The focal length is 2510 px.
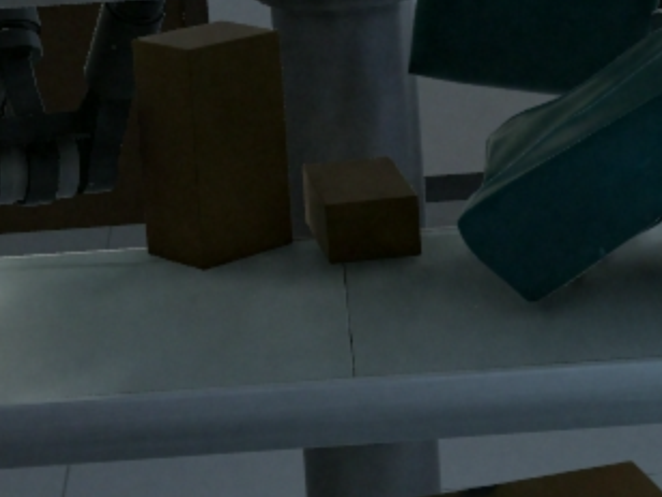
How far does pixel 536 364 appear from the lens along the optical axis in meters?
1.940

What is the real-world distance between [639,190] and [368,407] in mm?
294

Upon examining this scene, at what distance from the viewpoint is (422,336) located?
6.615ft

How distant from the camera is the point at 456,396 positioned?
192.9 cm

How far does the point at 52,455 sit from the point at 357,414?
23.6 centimetres

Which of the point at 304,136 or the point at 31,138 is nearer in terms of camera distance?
the point at 31,138

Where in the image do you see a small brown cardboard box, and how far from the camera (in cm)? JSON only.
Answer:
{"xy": [377, 192], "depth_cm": 222.2}

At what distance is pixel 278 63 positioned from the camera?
2.238 m

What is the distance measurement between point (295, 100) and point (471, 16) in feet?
1.401

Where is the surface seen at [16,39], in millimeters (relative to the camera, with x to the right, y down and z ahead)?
(-317, -210, 2532)

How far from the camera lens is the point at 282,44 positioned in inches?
108.03

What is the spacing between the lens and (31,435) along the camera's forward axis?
192.7 centimetres

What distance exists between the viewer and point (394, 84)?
8.984ft

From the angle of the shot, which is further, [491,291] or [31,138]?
[31,138]

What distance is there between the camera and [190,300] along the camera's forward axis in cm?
214.5

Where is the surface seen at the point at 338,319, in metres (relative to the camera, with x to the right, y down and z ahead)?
(0.006, 0.058, 2.071)

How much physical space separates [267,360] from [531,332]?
0.213 metres

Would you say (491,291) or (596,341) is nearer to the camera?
(596,341)
